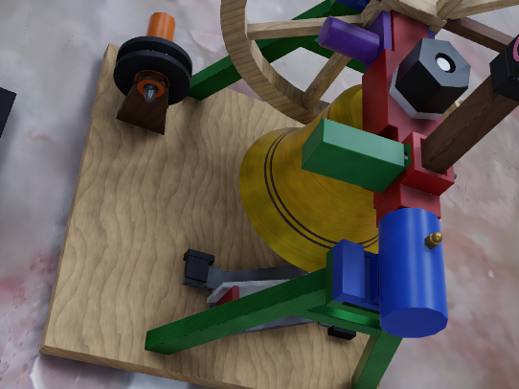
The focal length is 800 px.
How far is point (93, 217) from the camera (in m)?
0.41
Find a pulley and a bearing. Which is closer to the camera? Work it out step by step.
Pulley: pixel (127, 58), depth ≈ 40.9 cm
Bearing: pixel (400, 261), depth ≈ 31.2 cm
Compare the depths: 31.2 < 40.9
Answer: bearing
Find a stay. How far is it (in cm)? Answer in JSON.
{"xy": [457, 135], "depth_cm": 30.9}
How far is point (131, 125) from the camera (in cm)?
44.5
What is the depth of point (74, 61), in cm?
46.0
